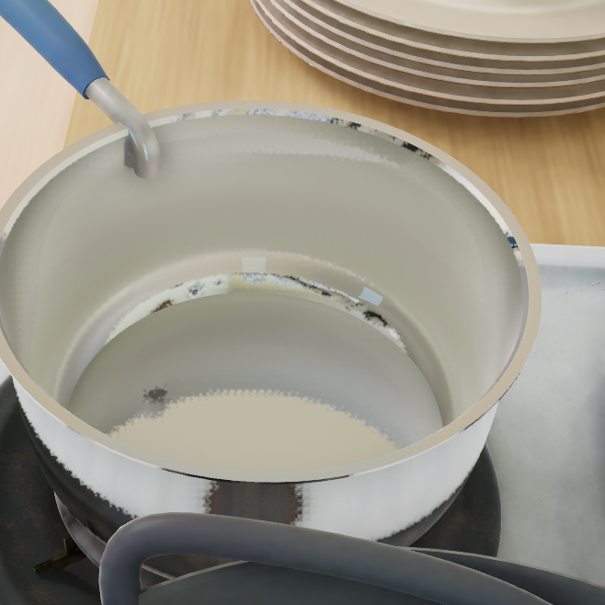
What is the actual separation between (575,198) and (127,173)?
0.852 feet

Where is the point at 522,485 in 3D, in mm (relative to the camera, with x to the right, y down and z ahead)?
(79, 66, 433)

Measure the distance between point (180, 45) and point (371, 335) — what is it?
28.2 cm

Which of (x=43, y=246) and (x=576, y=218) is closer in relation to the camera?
(x=43, y=246)

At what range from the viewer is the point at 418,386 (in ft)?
1.447

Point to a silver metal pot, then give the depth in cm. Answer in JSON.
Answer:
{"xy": [336, 323], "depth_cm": 46.2}

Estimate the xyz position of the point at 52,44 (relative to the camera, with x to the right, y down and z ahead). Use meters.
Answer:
(-0.088, -0.091, 0.428)

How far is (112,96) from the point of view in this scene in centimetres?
42.1

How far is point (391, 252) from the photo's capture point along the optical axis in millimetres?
450

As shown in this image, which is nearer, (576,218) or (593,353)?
(593,353)

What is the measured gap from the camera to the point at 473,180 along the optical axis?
16.03 inches

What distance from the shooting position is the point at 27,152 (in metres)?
0.634

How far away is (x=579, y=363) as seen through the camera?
1.572 feet

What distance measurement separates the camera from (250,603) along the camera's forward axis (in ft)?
0.947

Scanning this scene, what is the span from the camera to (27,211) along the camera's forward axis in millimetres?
389

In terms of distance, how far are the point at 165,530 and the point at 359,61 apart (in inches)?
15.78

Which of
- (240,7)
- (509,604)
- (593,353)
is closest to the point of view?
(509,604)

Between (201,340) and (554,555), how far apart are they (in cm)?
14.8
